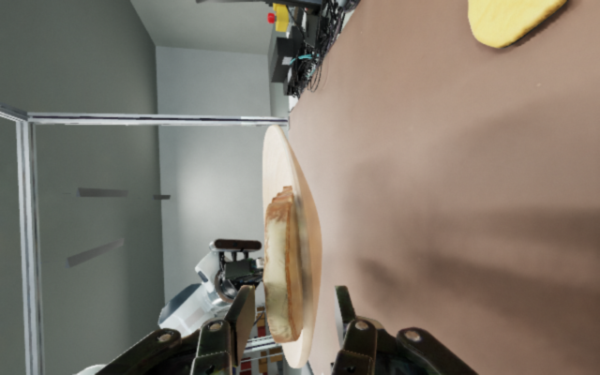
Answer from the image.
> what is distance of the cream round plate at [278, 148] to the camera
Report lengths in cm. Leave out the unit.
34.6
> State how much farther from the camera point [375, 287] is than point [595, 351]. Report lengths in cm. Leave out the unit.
32.8
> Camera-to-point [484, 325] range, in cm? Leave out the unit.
28.9
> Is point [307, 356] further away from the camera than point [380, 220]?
no
